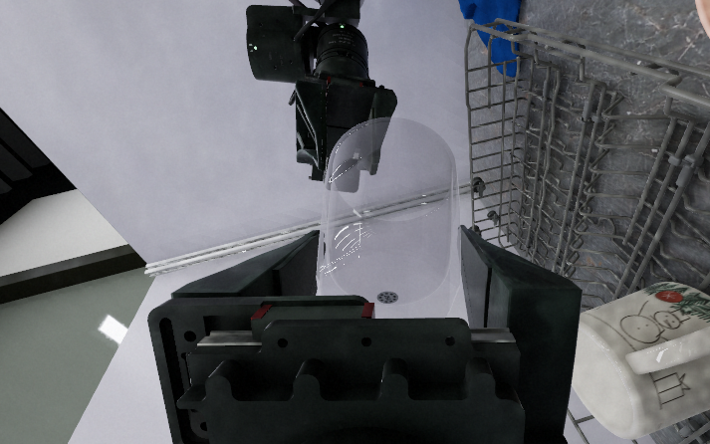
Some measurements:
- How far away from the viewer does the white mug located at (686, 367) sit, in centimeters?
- 19.6 centimeters
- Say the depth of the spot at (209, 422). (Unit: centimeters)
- 8.1 centimeters
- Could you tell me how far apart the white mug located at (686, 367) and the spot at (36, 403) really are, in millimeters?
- 1356 millimeters
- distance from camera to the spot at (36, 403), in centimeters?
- 98.4 centimeters
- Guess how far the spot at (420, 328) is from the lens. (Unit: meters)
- 0.073 meters
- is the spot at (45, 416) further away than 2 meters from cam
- no
